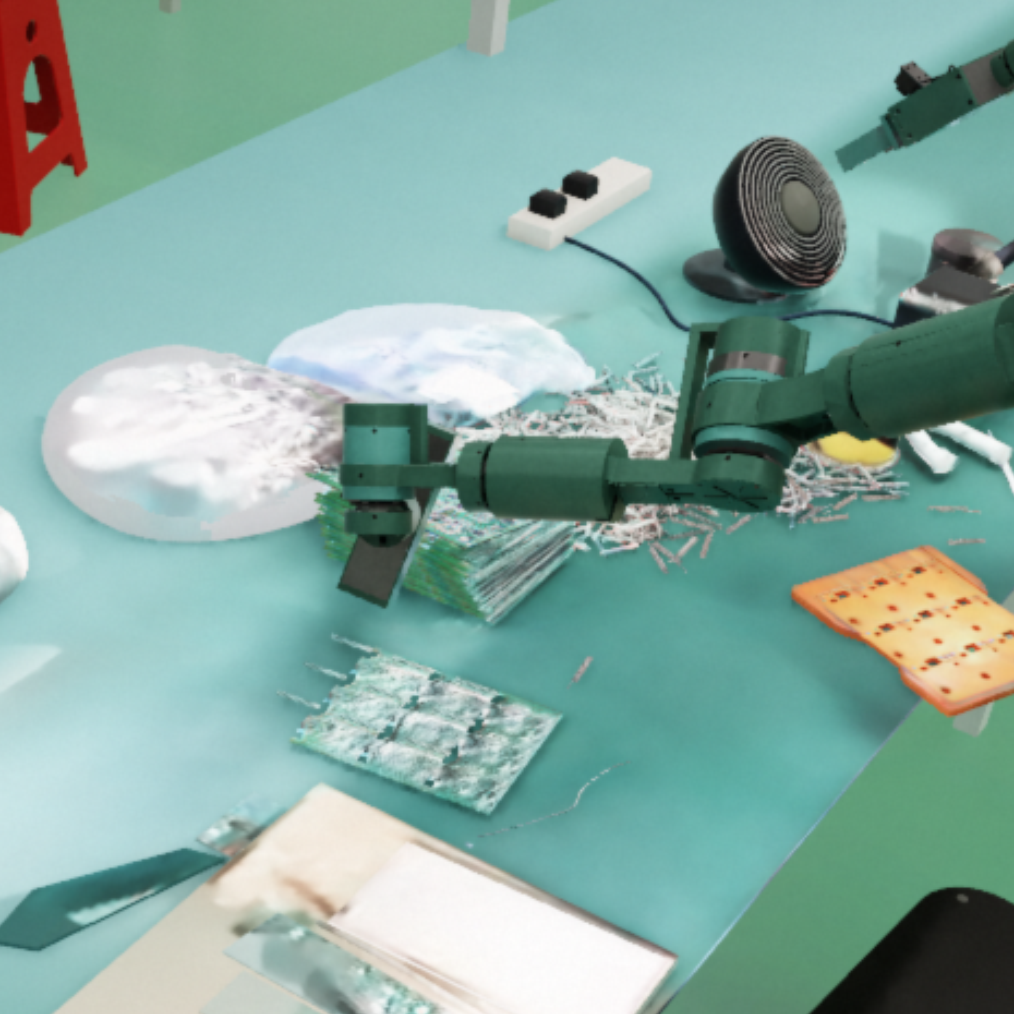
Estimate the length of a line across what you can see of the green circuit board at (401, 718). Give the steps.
True size ≈ 18.1 cm
Endpoints: (329, 692), (525, 763)
Size in the image = √((525 − 329)² + (763 − 692)²) = 208 px
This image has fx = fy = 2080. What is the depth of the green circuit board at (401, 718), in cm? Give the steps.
Distance = focal length × true size ÷ size in the image = 2080 × 18.1 ÷ 208 = 181.0 cm
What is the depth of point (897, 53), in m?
3.198
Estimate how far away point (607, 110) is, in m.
2.912
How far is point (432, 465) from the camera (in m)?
1.499
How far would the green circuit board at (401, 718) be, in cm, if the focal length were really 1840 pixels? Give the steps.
Distance = focal length × true size ÷ size in the image = 1840 × 18.1 ÷ 208 = 160.1 cm
